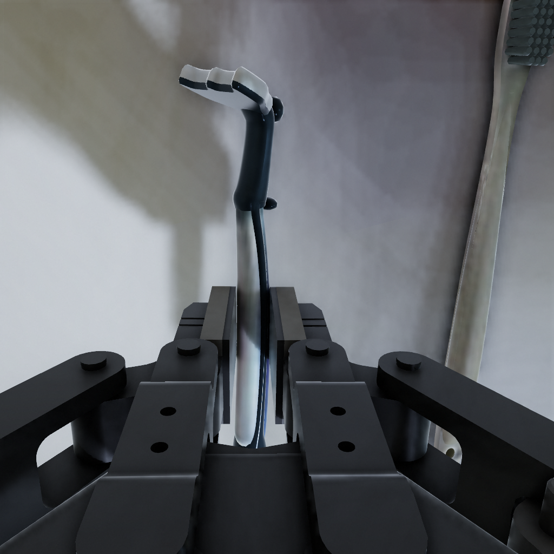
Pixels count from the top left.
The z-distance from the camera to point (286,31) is 170 mm.
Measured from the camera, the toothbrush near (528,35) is 159 mm away.
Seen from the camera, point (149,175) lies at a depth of 183 mm.
